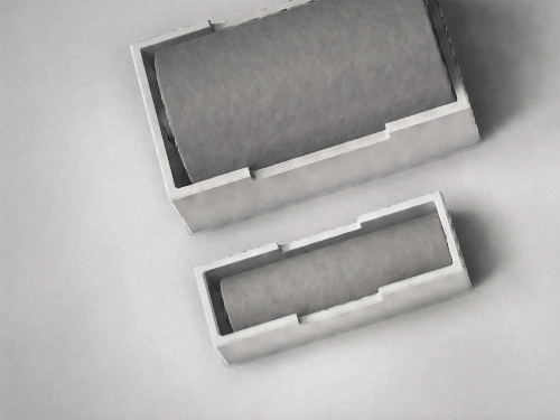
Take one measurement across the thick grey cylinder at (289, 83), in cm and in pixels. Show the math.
Physical size ≈ 6.0 cm
Opposite edges: (162, 124), (437, 37)
Size in pixels = √((437 - 162)² + (124 - 37)²) = 288 px
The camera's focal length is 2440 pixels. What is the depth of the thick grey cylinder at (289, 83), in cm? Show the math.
Distance = focal length × physical size / size in pixels = 2440 × 6.0 / 288 = 50.8 cm
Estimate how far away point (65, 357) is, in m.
0.529
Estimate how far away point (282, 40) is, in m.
0.511
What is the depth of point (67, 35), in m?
0.556
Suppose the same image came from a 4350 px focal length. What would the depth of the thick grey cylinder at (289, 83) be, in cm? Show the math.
Distance = focal length × physical size / size in pixels = 4350 × 6.0 / 288 = 90.6 cm
